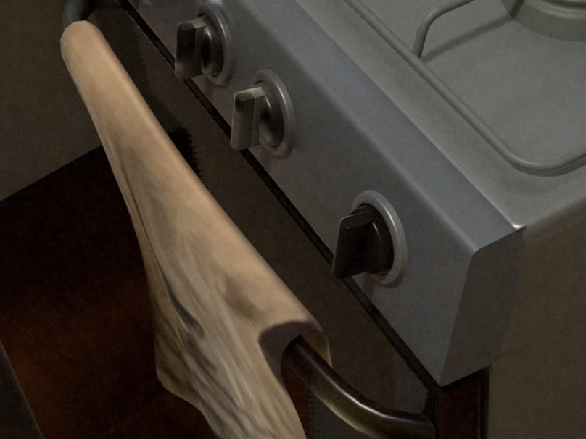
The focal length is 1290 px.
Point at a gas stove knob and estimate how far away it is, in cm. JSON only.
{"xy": [265, 109], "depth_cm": 74.7}
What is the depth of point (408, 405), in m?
0.75
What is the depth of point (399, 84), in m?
0.70
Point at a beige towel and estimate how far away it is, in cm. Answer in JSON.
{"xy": [197, 247], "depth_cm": 82.2}
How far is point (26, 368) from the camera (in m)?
1.77
